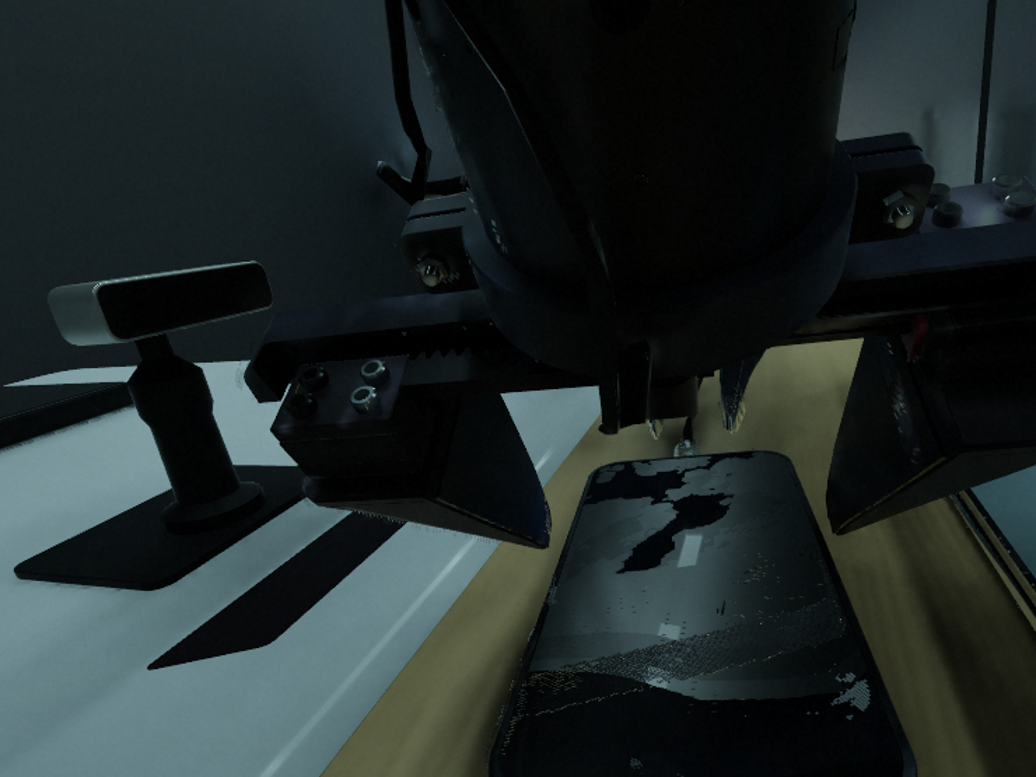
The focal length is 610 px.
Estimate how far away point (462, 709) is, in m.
0.151
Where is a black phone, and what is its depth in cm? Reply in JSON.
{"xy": [615, 716], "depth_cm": 12.8}
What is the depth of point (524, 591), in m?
0.196
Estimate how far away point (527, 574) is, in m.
0.206
